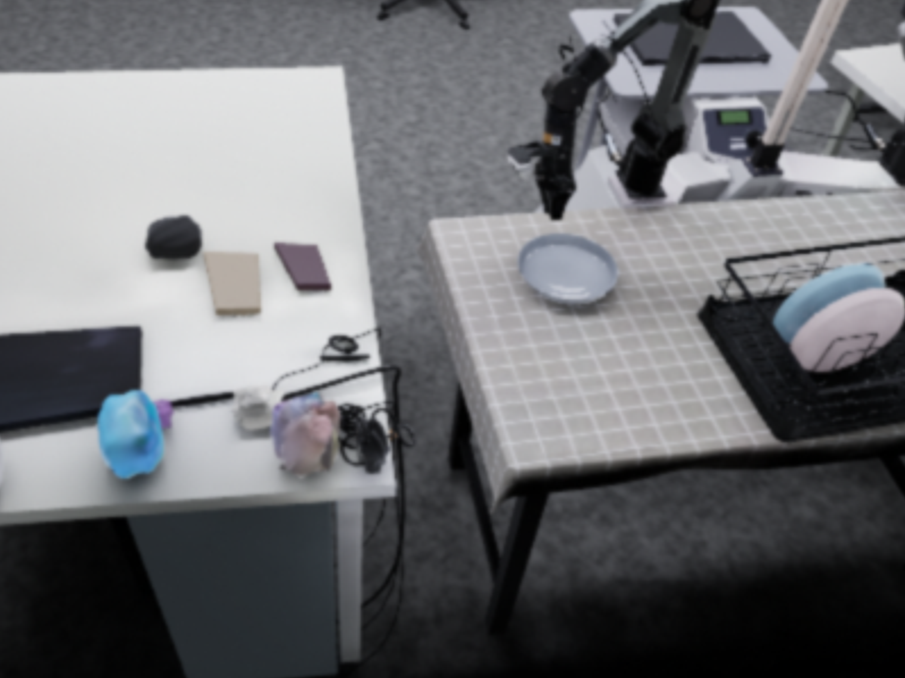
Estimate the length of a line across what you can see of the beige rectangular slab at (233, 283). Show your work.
Actual size ≈ 9.1 cm
Edge pixels: (208, 283), (260, 283)
Size in the image = 260 - 208 = 52 px
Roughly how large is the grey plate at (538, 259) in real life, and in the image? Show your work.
Actual size ≈ 17.9 cm
Edge pixels: (519, 268), (616, 268)
Size in the image = 616 - 519 = 97 px
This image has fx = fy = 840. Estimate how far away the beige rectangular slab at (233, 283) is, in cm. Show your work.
Distance = focal length * actual size / size in the image = 840 * 9.1 / 52 = 147.0 cm
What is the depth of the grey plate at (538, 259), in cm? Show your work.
Distance = focal length * actual size / size in the image = 840 * 17.9 / 97 = 155.0 cm
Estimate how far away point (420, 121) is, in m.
3.219
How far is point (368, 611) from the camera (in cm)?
187.5
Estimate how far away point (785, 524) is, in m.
2.068
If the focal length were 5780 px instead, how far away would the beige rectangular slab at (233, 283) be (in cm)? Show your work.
Distance = focal length * actual size / size in the image = 5780 * 9.1 / 52 = 1011.5 cm
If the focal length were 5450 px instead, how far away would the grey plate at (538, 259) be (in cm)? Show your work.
Distance = focal length * actual size / size in the image = 5450 * 17.9 / 97 = 1005.7 cm
